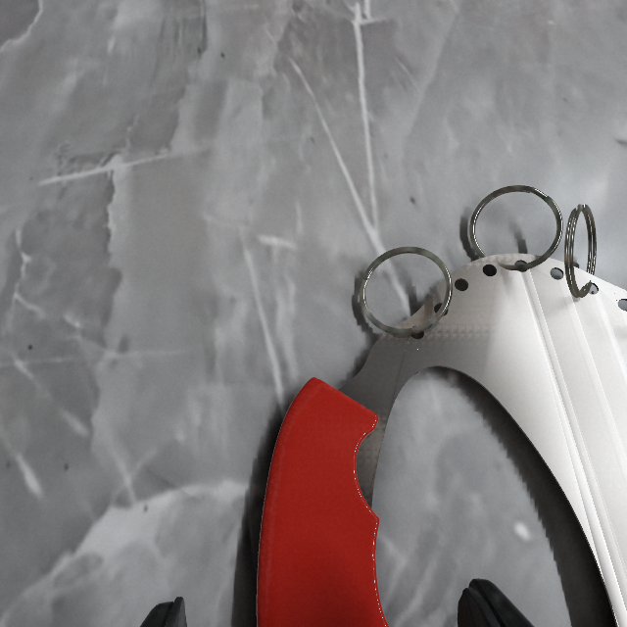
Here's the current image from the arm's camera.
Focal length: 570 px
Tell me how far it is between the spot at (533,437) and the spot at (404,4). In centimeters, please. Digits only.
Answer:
14.9
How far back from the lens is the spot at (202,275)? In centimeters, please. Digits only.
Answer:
15.6
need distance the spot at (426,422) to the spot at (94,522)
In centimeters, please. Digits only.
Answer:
8.3
